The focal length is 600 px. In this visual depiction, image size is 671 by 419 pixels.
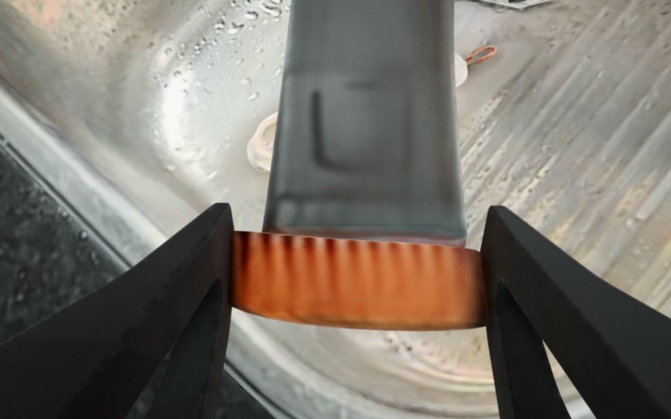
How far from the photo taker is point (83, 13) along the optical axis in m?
0.427

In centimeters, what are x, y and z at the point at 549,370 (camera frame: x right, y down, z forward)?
(3.6, 2.7, 10.1)

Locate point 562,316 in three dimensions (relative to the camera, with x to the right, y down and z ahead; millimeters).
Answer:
(29, 14, 77)

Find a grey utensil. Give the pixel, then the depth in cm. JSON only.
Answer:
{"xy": [401, 212], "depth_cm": 11.5}

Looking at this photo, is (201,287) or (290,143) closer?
(201,287)

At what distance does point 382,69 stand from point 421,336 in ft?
0.661

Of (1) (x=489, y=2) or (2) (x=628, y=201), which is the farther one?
(1) (x=489, y=2)

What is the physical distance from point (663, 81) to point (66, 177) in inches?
11.86

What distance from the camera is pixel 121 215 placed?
25.1 cm

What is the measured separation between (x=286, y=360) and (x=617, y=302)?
0.159 metres

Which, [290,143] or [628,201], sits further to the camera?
[628,201]

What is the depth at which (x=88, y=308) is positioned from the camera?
72 mm

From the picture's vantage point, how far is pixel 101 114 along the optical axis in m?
0.435

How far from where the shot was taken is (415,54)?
5.06 inches

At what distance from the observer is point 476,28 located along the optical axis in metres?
0.480

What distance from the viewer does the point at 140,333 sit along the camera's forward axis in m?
0.071

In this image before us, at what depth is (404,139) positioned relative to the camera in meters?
0.121
